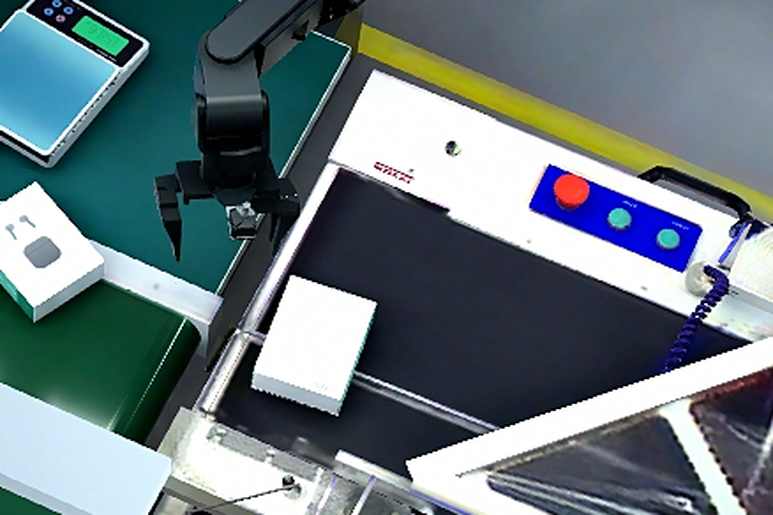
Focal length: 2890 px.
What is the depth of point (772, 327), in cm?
321.8
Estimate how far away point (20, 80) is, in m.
3.306
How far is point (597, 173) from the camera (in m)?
3.288
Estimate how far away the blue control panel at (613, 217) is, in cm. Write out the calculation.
True size ≈ 19.0 cm
Edges: (538, 185), (693, 251)
Size in pixels = √((693 − 538)² + (251 − 185)²) = 168 px
Distance = focal length × true size / size in pixels = 2890 × 19.0 / 168 = 326.8 cm
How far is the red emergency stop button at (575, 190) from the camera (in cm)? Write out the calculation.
True size ≈ 3.9 cm
Edges: (554, 190), (589, 190)
Size in pixels = 589 − 554 = 35 px
Distance = focal length × true size / size in pixels = 2890 × 3.9 / 35 = 322.0 cm
